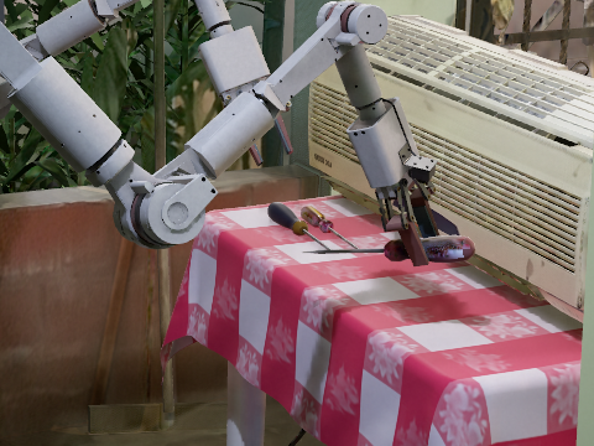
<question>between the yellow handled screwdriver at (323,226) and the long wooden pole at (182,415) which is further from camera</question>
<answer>long wooden pole</answer>
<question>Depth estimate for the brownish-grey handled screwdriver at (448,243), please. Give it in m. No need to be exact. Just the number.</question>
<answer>2.3</answer>
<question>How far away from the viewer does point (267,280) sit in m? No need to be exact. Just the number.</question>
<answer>2.6</answer>
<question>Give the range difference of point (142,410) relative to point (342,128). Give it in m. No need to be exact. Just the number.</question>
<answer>1.1</answer>
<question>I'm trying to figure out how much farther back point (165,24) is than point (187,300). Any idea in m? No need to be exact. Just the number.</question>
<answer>1.2</answer>
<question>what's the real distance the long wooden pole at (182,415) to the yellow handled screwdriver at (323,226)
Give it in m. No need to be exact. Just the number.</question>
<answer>1.3</answer>
